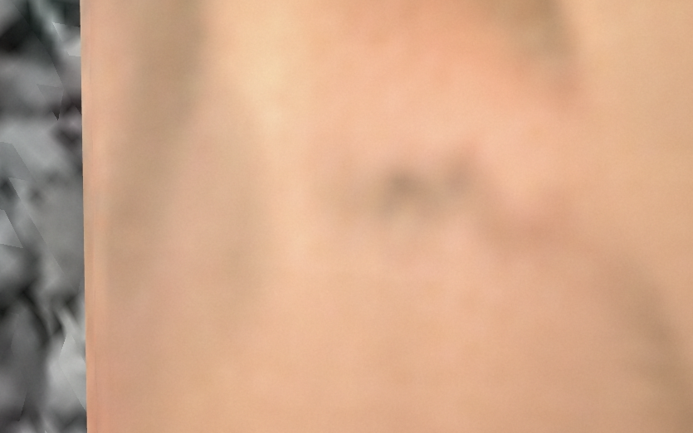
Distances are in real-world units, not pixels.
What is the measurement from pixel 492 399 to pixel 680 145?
0.68 inches

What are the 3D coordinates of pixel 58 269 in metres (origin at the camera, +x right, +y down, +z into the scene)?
(-0.060, 0.011, 0.202)

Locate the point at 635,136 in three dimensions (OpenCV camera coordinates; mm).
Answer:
(16, -4, 53)

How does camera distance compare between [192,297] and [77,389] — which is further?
[77,389]

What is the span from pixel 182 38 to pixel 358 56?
10 millimetres

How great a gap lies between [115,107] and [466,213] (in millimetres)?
21

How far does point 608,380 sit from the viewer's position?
5.2 cm

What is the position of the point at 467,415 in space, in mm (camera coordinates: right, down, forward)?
(7, 11, 53)

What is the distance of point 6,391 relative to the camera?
20.3cm

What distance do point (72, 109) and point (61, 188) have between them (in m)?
0.017

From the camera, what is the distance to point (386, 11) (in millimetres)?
55

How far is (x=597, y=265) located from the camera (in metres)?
0.053

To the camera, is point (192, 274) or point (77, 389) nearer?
point (192, 274)

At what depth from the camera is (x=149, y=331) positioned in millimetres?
55

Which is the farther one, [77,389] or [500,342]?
[77,389]

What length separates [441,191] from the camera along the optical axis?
2.12 inches

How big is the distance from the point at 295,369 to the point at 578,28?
25 mm

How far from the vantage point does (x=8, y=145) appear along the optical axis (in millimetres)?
206

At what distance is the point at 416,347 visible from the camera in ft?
0.175

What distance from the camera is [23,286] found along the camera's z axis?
0.205 m
